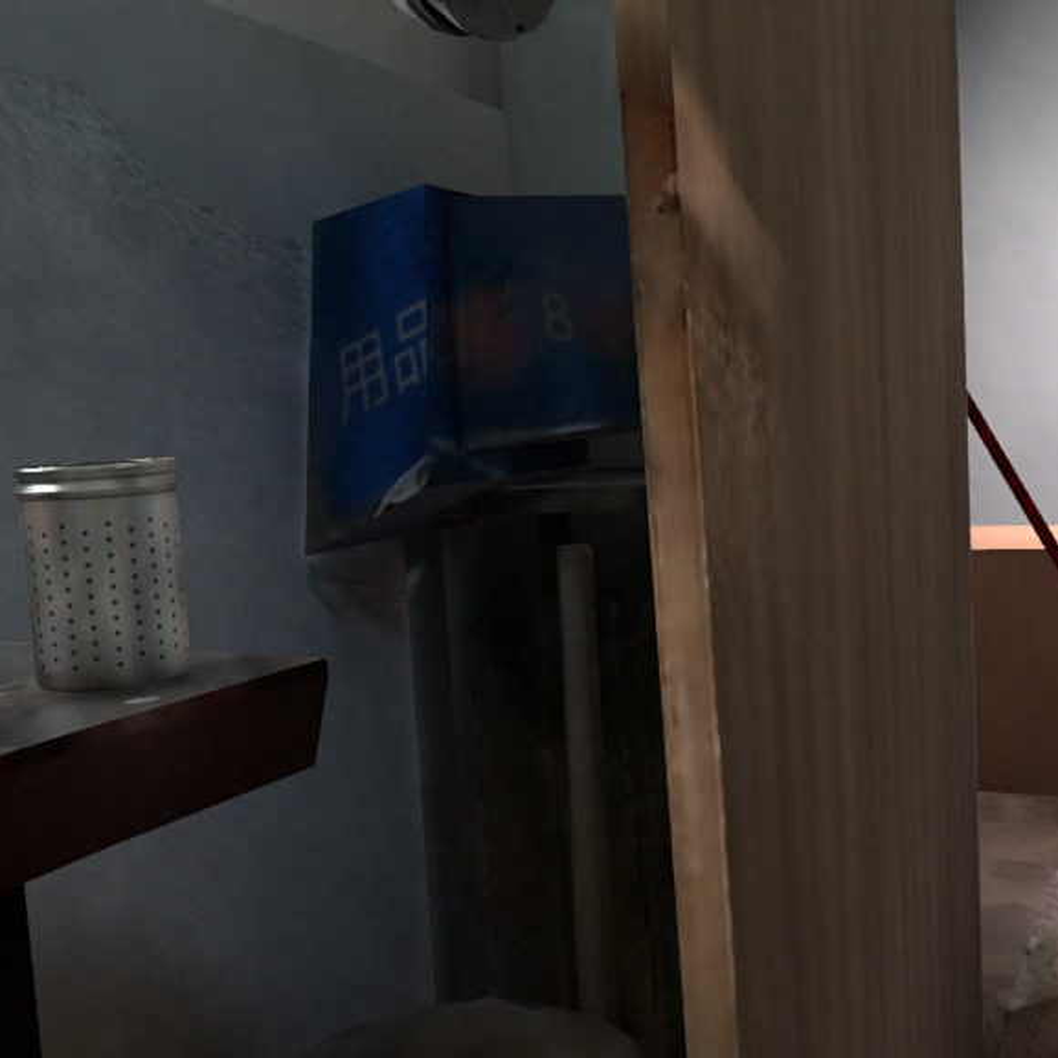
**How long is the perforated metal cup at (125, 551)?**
54 mm.

